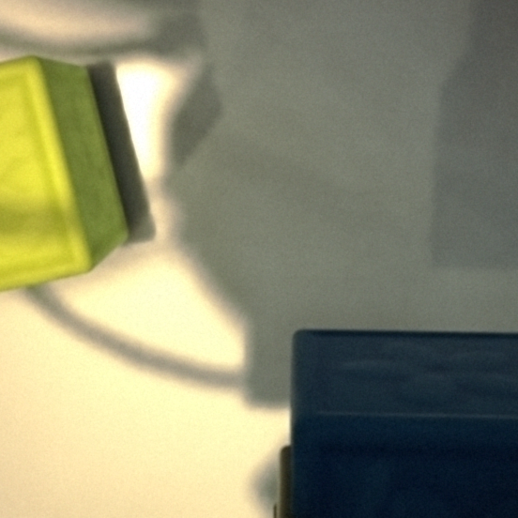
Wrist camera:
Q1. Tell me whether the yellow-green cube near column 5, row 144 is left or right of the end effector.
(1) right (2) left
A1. (2)

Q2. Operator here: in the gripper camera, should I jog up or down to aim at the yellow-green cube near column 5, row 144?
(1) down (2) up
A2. (2)

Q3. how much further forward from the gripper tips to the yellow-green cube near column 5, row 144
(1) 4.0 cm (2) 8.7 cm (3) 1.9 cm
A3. (1)

